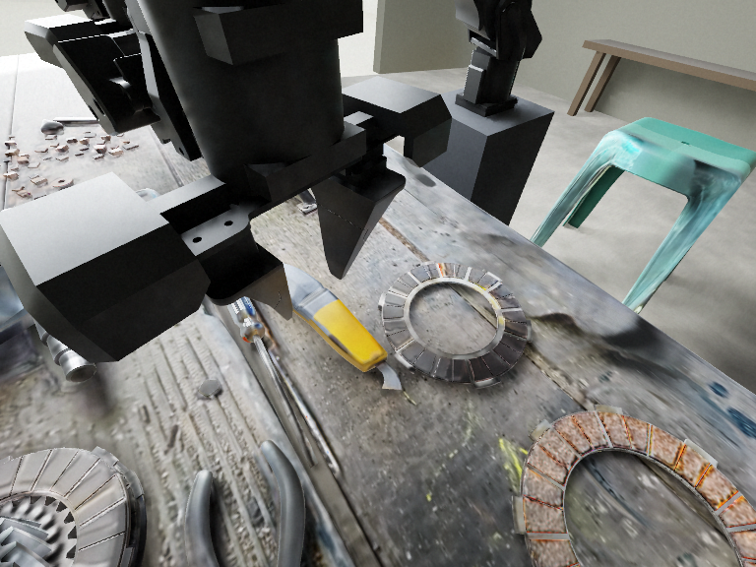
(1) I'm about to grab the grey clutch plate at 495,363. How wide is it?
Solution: 10 cm
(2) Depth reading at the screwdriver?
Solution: 20 cm
